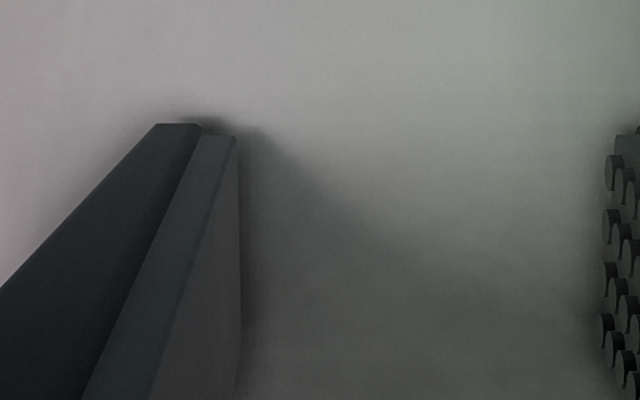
farther target (the spot at [168, 262], the spot at [13, 21]): The spot at [13, 21]
the spot at [1, 46] observed depth: 114 mm
spatial distance the spot at [516, 163] to the spot at [168, 262]: 48 mm
the spot at [516, 163] z-depth: 113 mm
measured depth of the spot at [469, 249]: 114 mm
sensor-to-spot at [621, 185] distance: 100 mm
the spot at [210, 26] depth: 114 mm
